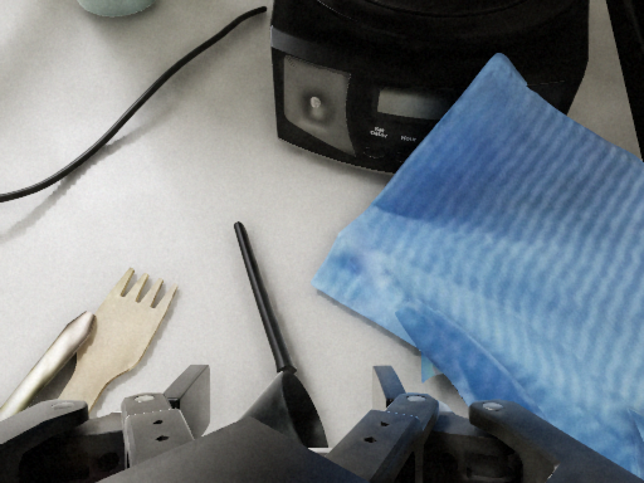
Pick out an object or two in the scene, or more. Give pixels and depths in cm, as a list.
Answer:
- black coffee scoop (278,399): 16.7 cm
- wooden fork (108,344): 20.7 cm
- black power cord (55,176): 24.7 cm

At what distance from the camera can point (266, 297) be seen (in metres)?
0.208

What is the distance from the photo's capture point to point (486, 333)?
0.652 ft

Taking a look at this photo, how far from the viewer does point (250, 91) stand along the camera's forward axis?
28.9 centimetres

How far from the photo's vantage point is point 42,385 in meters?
0.194

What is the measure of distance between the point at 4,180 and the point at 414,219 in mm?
210

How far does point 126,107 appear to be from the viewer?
0.281 m

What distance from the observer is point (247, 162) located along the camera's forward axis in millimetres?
261

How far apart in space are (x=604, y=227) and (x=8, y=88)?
0.331 meters

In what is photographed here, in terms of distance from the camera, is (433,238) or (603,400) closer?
(603,400)

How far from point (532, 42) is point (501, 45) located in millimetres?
16

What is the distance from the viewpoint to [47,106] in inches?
11.09

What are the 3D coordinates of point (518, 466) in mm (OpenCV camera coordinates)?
(50, 57, 125)

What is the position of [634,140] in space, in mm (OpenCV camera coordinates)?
(171, -55, 270)

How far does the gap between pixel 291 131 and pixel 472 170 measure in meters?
0.093

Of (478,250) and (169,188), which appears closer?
(478,250)

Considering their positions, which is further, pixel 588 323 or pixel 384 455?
pixel 588 323

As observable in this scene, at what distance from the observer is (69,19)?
1.056 ft
